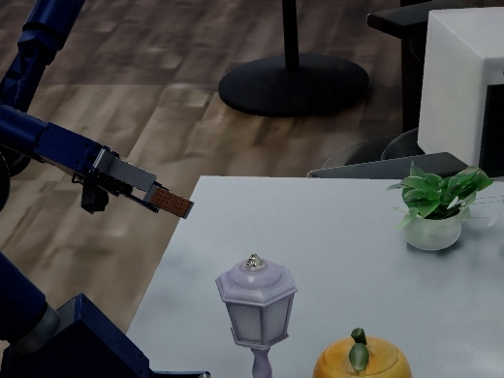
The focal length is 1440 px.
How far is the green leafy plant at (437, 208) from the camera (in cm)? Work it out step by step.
Actual size ≈ 9.0 cm
Endpoints: (434, 249), (441, 177)
Apparent size = √((441 − 434)² + (249 − 177)²) = 72 px
Distance = focal length × actual size ÷ apparent size = 1440 × 9.0 ÷ 72 = 180.0 cm
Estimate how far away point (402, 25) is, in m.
2.66
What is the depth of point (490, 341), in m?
1.55
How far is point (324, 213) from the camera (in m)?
1.84
